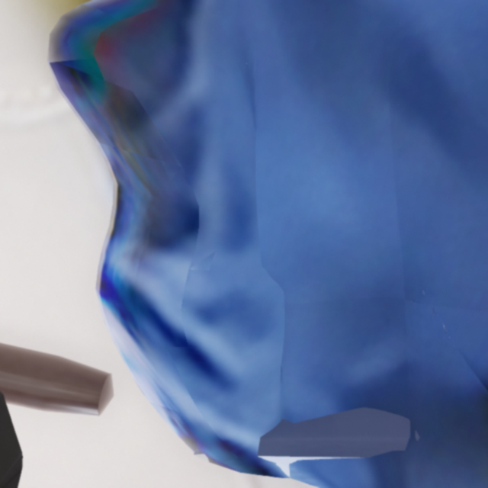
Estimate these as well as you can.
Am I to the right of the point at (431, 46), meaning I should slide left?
No.
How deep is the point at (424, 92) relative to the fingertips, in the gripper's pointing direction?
42 millimeters.
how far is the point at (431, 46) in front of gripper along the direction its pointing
45 millimeters.
